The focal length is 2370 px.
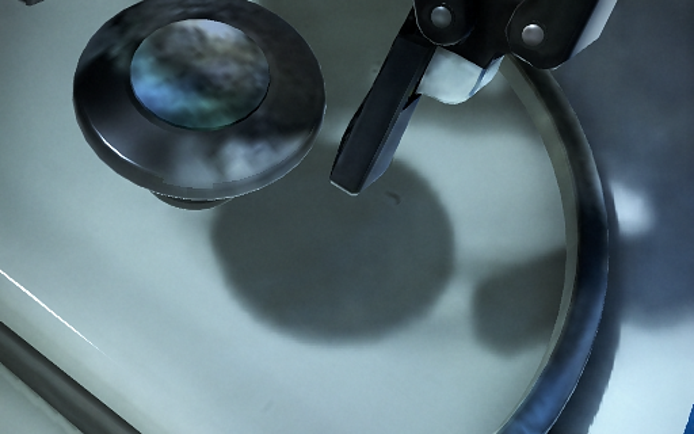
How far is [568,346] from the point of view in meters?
0.528

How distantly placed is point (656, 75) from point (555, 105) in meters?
0.031

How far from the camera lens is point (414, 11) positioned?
0.476m

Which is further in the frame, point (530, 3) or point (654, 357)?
point (654, 357)

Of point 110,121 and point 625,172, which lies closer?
point 110,121

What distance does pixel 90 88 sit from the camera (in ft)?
1.643

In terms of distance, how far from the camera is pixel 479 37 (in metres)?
0.474

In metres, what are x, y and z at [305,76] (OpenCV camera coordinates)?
(-0.009, -0.030, 0.508)

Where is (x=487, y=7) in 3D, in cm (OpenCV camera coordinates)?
(2.8, -4.2, 47.2)

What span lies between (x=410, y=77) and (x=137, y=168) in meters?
0.061

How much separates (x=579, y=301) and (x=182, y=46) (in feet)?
0.354

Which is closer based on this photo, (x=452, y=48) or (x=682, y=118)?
(x=452, y=48)

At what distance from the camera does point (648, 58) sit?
58.5 cm

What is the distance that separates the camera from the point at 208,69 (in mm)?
502

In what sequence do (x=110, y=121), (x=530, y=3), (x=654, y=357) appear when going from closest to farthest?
(x=530, y=3) < (x=110, y=121) < (x=654, y=357)

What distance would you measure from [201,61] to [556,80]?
0.113 metres

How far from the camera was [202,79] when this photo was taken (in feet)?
1.643

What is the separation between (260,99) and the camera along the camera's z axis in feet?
1.640

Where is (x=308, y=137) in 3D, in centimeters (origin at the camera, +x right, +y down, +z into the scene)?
(-0.8, -1.7, 50.1)

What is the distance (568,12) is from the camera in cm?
46.1

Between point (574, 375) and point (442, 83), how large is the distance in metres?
0.084

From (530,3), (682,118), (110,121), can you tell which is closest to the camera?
(530,3)

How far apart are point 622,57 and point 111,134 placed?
15.0 cm
